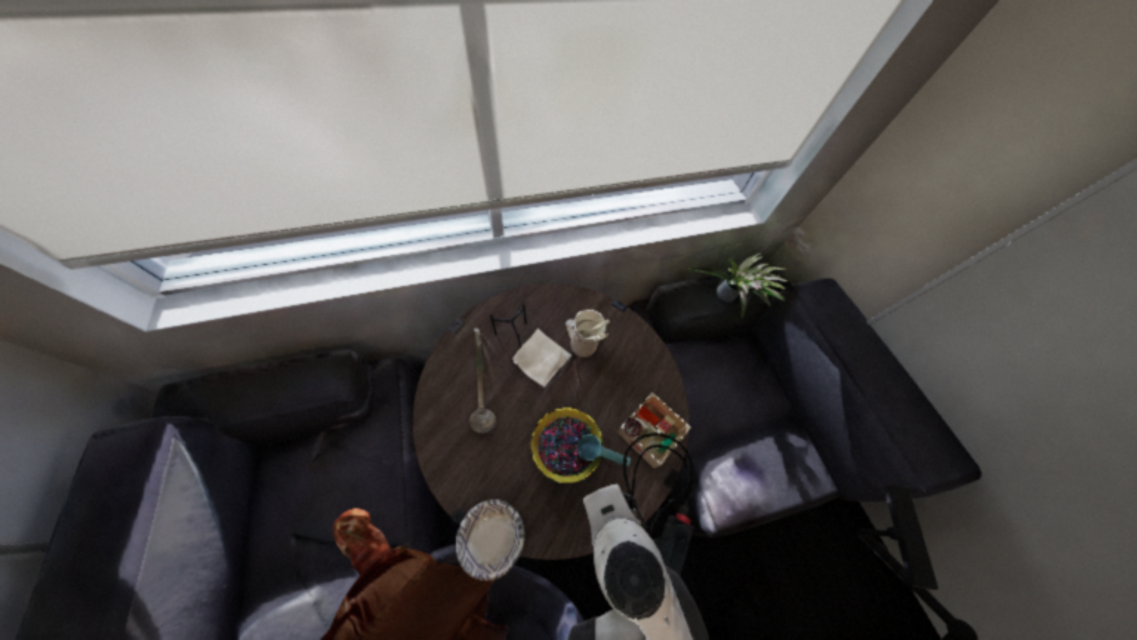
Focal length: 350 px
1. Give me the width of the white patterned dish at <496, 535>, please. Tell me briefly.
Somewhere near 5.9 in.
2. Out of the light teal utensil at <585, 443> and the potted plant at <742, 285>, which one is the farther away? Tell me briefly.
It would be the potted plant.
